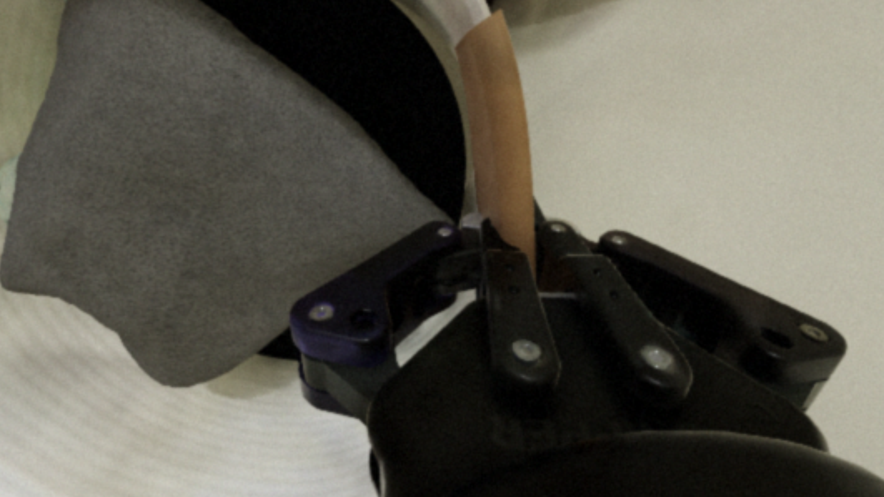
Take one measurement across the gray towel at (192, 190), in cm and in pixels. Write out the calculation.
Real size ≈ 17.7 cm
Opposite edges: (91, 316), (291, 68)
Size in pixels = √((291 − 91)² + (316 − 68)²) = 319 px
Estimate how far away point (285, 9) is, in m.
0.27
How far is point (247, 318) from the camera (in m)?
0.25
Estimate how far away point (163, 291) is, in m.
0.21
